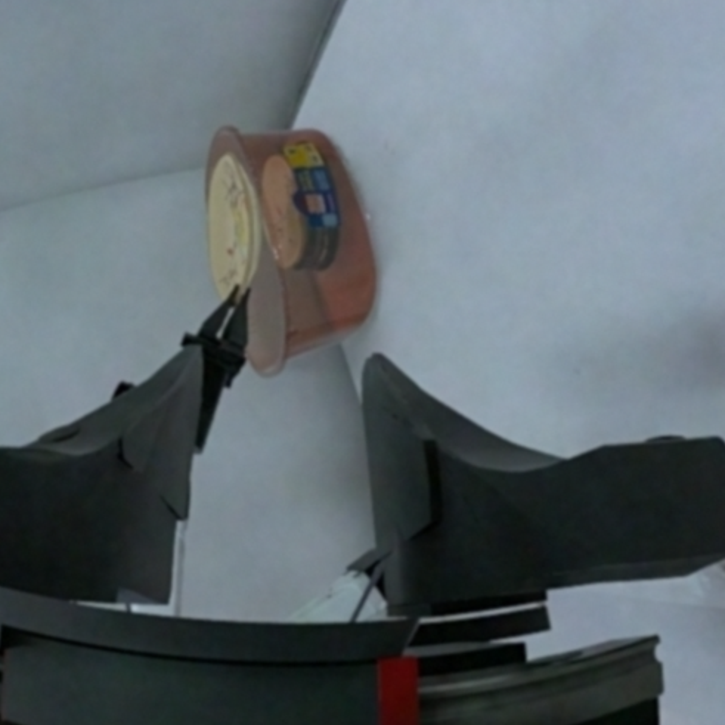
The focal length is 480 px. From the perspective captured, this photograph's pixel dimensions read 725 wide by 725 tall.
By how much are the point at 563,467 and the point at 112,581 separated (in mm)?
69

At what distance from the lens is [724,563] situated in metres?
0.29

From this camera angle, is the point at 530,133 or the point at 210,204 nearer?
the point at 530,133

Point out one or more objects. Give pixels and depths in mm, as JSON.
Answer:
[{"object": "cream bird plate", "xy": [223, 207], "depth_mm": 623}]

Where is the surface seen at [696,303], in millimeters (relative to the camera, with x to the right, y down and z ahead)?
(247, -39, 294)

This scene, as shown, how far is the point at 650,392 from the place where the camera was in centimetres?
34.9

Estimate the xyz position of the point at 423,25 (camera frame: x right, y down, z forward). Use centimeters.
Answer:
(8.1, -37.0, 44.0)

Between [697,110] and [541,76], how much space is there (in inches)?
5.87

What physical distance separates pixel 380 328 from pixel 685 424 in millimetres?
484

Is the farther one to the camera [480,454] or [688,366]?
[688,366]

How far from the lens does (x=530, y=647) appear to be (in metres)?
0.55

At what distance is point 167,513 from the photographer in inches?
4.30

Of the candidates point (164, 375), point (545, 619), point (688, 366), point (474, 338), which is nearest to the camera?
point (545, 619)

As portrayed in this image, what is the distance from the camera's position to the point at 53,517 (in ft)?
0.17

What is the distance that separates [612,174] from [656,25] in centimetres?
12.5

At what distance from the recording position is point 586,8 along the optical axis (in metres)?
0.28

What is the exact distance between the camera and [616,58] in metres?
0.28

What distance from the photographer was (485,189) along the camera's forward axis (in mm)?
458
